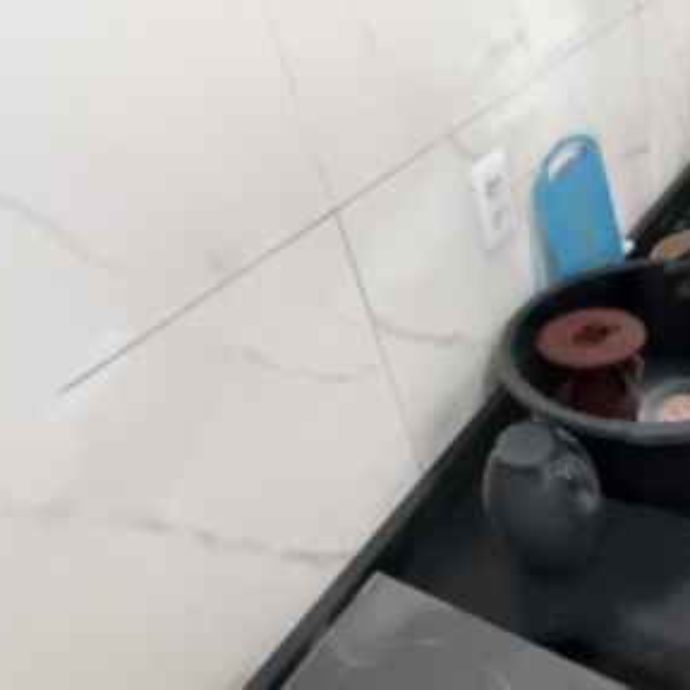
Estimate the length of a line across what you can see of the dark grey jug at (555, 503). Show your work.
Real span ≈ 11.5 cm
Endpoints: (493, 525), (598, 489)
Span in the image = √((598 − 493)² + (525 − 489)²) = 111 px
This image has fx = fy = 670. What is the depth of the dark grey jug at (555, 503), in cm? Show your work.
Distance = focal length × real span ÷ span in the image = 670 × 11.5 ÷ 111 = 69.4 cm
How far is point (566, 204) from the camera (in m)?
0.994
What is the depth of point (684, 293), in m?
0.777
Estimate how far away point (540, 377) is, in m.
0.968
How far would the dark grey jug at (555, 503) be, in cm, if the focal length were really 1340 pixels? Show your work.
Distance = focal length × real span ÷ span in the image = 1340 × 11.5 ÷ 111 = 138.8 cm
